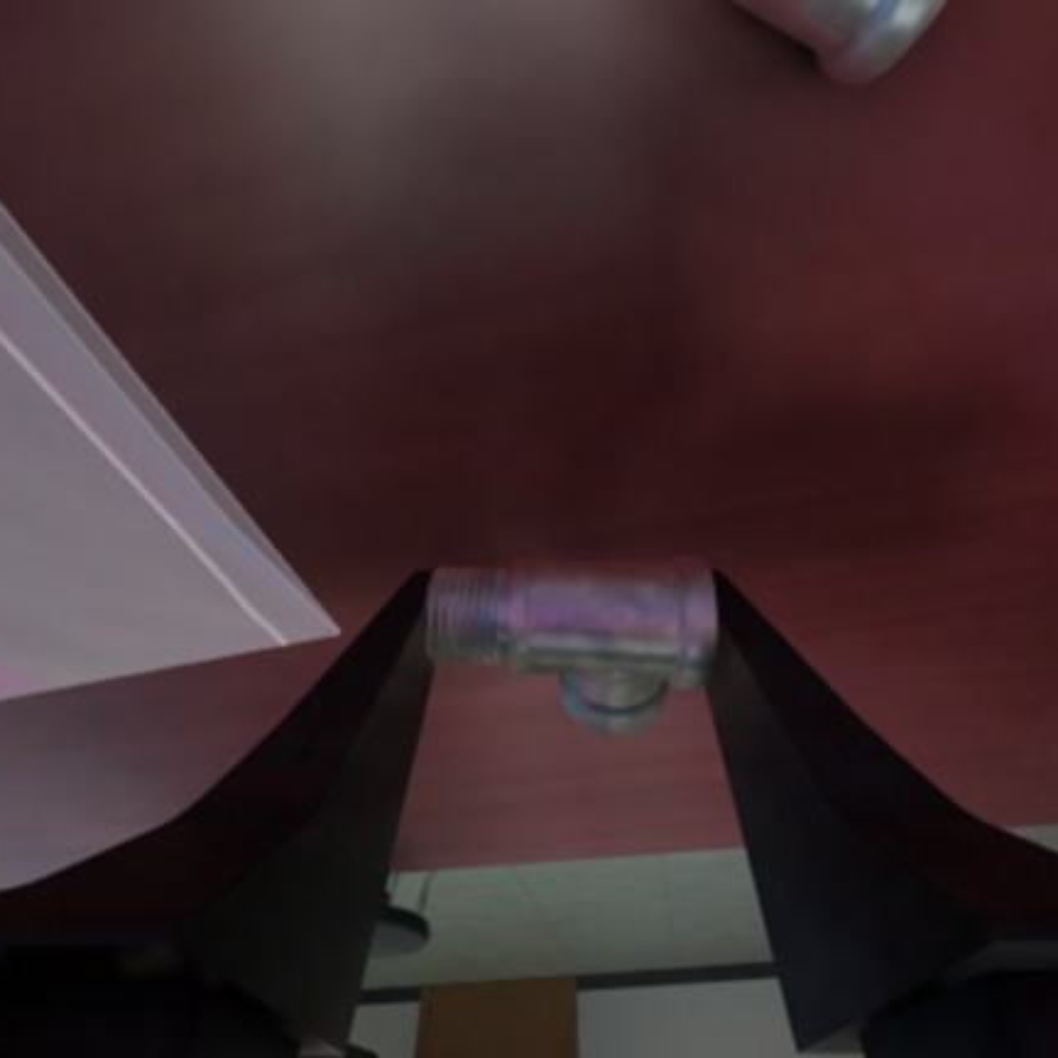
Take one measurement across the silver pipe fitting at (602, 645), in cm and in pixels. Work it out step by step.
True size ≈ 5.3 cm
Edge pixels: (426, 648), (714, 644)
Size in pixels = √((714 − 426)² + (648 − 644)²) = 288 px
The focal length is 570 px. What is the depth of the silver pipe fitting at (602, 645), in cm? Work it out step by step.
Depth = focal length × true size / size in pixels = 570 × 5.3 / 288 = 10.5 cm
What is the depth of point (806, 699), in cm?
8.6
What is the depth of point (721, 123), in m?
0.094
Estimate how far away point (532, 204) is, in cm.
10.1
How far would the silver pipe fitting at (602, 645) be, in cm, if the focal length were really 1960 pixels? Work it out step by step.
Depth = focal length × true size / size in pixels = 1960 × 5.3 / 288 = 36.1 cm
